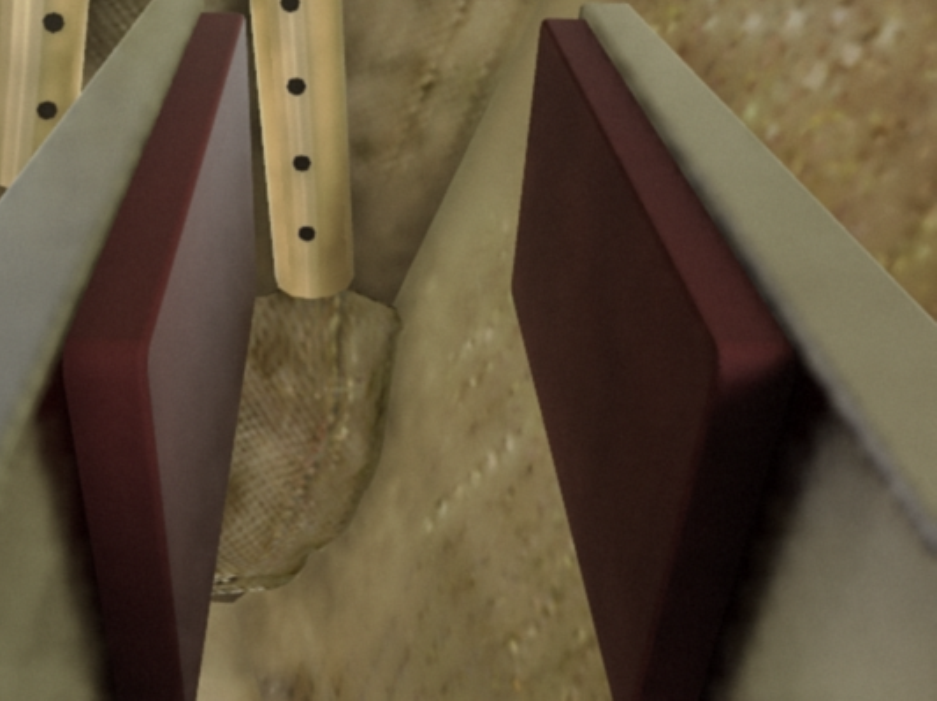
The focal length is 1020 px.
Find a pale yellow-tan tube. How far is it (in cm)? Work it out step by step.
Position in the image: (303, 162)
Endpoints: (256, 79), (344, 73)
Size in pixels = sqrt((344 - 256)^2 + (79 - 73)^2) = 88 px
True size ≈ 1.5 cm
Depth = focal length * true size / size in pixels = 1020 * 1.5 / 88 = 17.4 cm
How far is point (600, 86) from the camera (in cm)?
6.0
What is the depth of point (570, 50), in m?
0.066
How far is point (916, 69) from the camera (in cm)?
12.1
